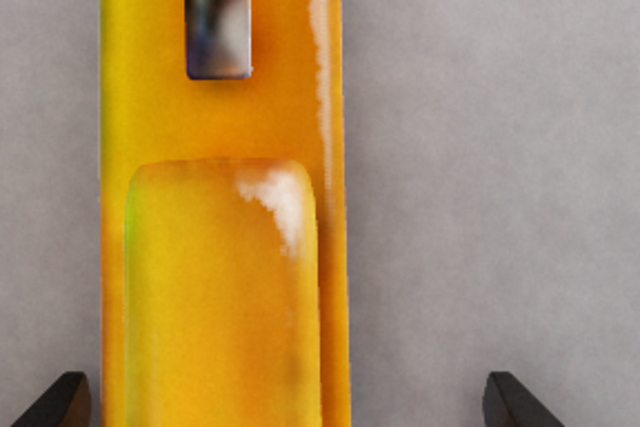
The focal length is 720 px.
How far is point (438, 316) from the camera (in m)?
0.176
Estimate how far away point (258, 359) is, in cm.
11.5
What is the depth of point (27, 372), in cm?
17.5
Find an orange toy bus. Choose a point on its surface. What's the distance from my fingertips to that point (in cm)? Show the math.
Where the fingertips would meet: pixel (287, 390), depth ~ 15.0 cm
Orange toy bus: pixel (216, 127), depth ~ 12.1 cm
Ahead = object depth - fingertip depth = 12.1 - 15.0 = -2.9 cm
Right of the fingertips ~ -1.2 cm
Down from the fingertips ~ -4.9 cm
Distance = sqrt(ahead**2 + right**2 + down**2) = sqrt((-2.9)**2 + (-1.2)**2 + (-4.9)**2) = 5.8 cm
